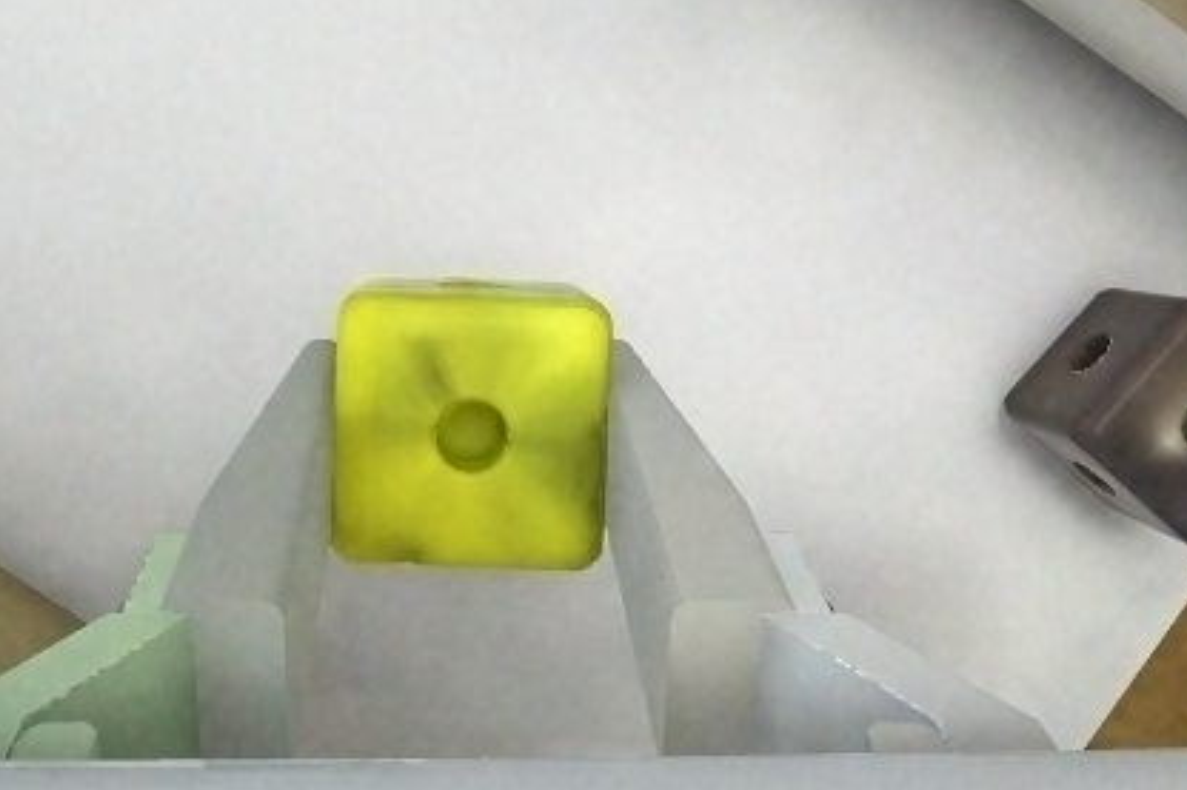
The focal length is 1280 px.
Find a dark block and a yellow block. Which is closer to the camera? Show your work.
Dark block: at (1145, 406), depth: about 23.2 cm
Yellow block: at (475, 366), depth: about 15.9 cm
Compare the depths: 15.9 < 23.2
Closer to the camera: yellow block
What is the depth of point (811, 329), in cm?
26.5
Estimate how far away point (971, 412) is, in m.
0.267
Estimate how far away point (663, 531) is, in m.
0.127
